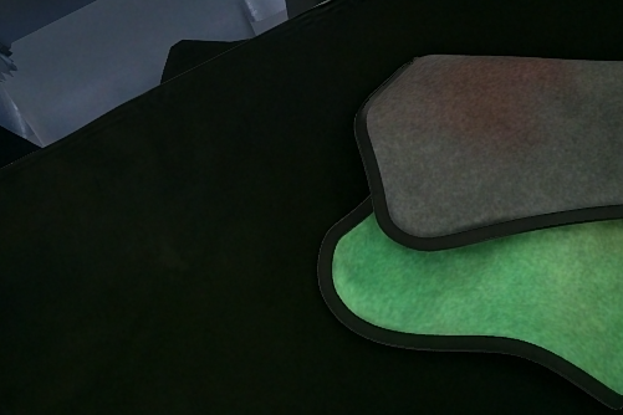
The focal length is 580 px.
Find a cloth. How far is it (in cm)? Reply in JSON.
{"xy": [489, 251], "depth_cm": 31.5}
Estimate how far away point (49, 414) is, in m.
0.337
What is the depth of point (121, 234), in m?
0.359
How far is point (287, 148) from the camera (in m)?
0.357
